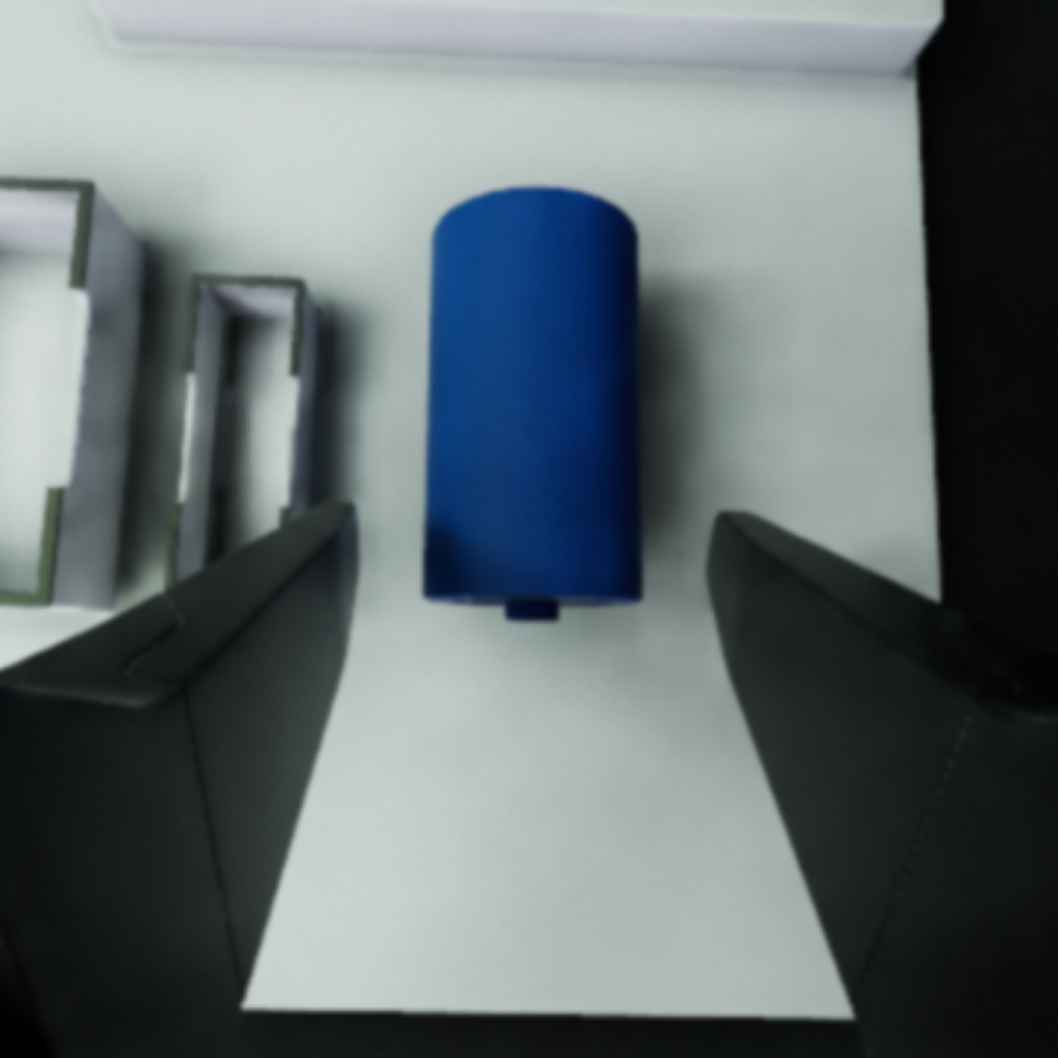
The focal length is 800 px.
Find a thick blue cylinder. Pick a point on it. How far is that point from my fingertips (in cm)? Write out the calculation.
Where the fingertips would meet: at (535, 543), depth ≈ 11.0 cm
Thick blue cylinder: at (509, 324), depth ≈ 11.0 cm
Ahead = object depth - fingertip depth = 11.0 - 11.0 = 0.0 cm
Right of the fingertips ≈ -0.3 cm
Down from the fingertips ≈ -3.0 cm
Distance = √(ahead² + right² + down²) = √(0.0² + (-0.3)² + (-3.0)²) = 3.0 cm
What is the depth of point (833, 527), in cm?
14.1
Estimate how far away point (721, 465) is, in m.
0.14
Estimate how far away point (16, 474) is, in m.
0.14
